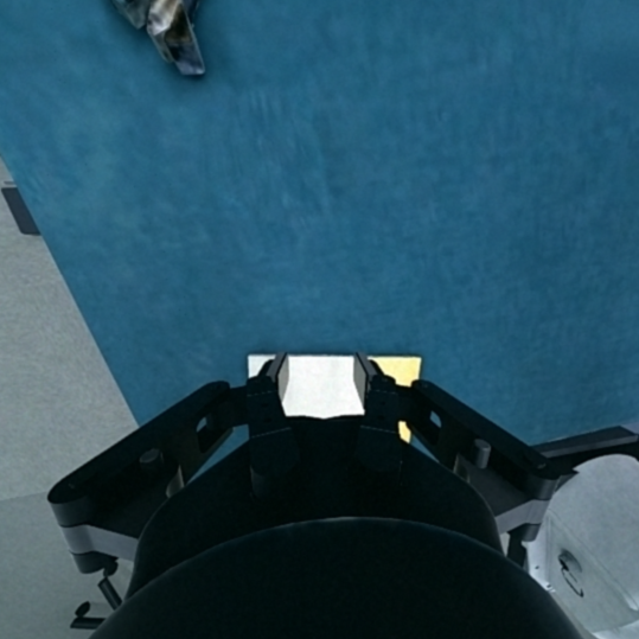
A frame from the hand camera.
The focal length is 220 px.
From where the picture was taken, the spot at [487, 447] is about 2.5 in away.
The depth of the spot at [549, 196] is 6.9 in.
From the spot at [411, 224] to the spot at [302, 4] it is 5.9 in.
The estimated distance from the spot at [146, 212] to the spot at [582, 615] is 23.2 in.
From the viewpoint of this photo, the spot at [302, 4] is 6.1 in away.
